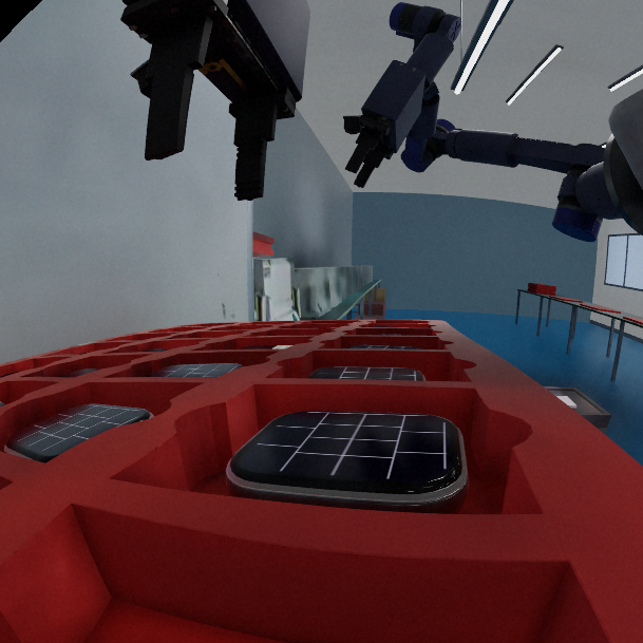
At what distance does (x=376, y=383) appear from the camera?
105 mm

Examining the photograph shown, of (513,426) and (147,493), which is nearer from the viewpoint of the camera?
(147,493)

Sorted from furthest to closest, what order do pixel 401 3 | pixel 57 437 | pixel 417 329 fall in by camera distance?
pixel 401 3, pixel 417 329, pixel 57 437

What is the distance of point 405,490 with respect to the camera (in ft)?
0.184

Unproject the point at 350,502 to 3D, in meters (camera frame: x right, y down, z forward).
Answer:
(0.004, 0.030, 0.058)

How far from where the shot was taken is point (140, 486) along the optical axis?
47 millimetres

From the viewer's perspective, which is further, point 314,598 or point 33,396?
point 33,396

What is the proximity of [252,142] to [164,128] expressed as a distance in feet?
0.303

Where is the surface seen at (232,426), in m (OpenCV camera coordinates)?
(-0.024, 0.027, 0.095)

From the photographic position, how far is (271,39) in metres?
0.163

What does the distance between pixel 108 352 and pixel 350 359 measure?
17.8 cm

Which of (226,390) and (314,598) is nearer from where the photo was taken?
(314,598)

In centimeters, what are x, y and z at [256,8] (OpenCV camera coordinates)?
(-4.1, -15.1, 13.7)

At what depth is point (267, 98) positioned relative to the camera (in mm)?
211

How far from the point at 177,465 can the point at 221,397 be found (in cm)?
3.0

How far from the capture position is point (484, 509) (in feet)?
0.202

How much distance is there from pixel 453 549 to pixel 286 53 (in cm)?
24.6

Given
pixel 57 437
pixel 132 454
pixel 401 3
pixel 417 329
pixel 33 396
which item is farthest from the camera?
pixel 401 3

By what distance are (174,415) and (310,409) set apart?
42mm

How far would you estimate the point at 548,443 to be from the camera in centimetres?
5.3

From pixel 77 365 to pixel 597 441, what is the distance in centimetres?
26.3

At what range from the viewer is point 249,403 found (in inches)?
4.22

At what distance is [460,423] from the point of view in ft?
0.318
